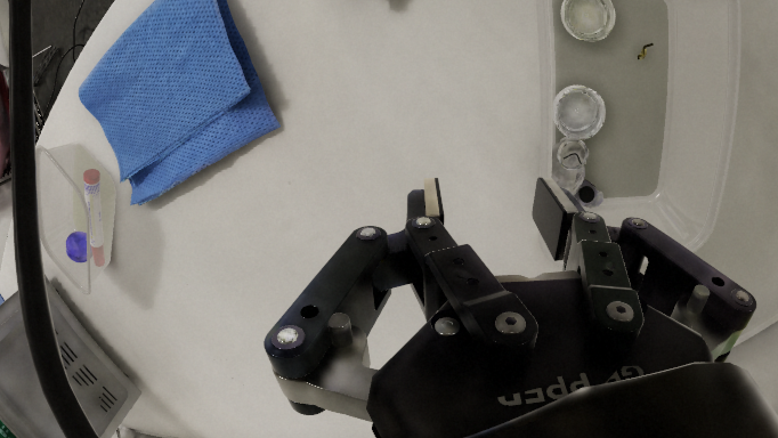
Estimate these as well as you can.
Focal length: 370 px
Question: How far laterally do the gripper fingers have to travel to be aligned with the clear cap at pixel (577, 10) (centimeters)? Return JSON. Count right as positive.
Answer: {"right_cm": 6.1}

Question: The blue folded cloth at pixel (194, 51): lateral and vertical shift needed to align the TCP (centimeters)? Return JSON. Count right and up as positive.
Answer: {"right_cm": -18.8, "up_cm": 7.2}

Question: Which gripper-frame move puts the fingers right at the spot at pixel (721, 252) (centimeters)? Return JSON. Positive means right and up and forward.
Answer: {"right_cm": 22.1, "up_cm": -7.5, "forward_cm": 3.7}

